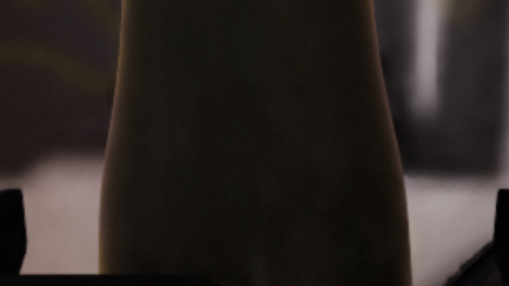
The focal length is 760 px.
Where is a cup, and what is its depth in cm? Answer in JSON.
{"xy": [299, 125], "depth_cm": 14.7}
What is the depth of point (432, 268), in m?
0.222
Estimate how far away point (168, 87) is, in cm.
15.0
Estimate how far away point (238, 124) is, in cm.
14.5
